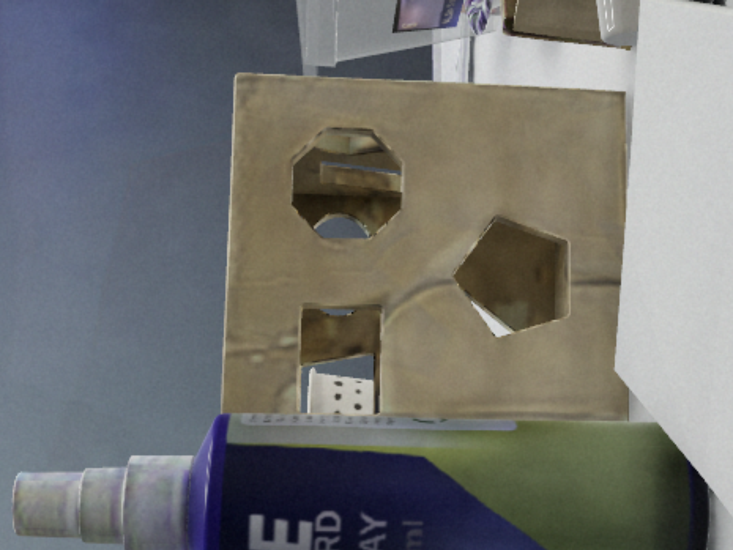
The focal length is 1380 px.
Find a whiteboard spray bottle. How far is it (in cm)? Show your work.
Pixel: (629, 481)
Endpoints: (189, 505), (708, 505)
Span in pixels = 708 − 189 = 519 px
True span ≈ 13.9 cm
Depth = focal length × true span ÷ span in pixels = 1380 × 13.9 ÷ 519 = 37.0 cm
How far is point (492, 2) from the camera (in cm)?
64.0
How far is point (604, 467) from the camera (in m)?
0.377
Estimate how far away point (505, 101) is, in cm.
49.6
